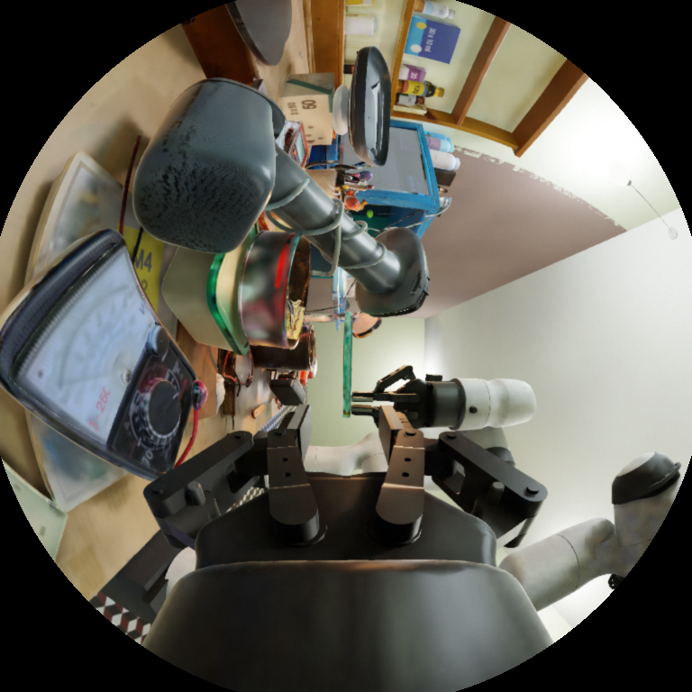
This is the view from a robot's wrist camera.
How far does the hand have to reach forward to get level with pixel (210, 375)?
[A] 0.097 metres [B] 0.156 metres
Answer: [B] 0.156 metres
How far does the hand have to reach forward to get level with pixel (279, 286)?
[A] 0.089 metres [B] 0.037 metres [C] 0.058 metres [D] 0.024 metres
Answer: [A] 0.089 metres
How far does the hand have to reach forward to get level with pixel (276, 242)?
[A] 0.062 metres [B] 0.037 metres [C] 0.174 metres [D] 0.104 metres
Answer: [D] 0.104 metres
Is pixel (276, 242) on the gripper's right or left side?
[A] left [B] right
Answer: [A] left
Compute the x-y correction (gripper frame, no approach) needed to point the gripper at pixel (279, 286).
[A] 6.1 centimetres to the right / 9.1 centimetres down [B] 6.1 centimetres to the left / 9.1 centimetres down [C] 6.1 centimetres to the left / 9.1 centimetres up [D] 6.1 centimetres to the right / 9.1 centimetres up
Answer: [C] 6.1 centimetres to the left / 9.1 centimetres up
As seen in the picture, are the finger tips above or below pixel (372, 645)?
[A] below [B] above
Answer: [B] above
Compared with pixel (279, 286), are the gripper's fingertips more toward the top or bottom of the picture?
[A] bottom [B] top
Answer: [A] bottom
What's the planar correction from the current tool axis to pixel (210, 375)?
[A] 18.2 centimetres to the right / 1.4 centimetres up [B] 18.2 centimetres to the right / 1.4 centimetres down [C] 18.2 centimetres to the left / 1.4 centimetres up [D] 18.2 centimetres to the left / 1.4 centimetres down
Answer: [D] 18.2 centimetres to the left / 1.4 centimetres down
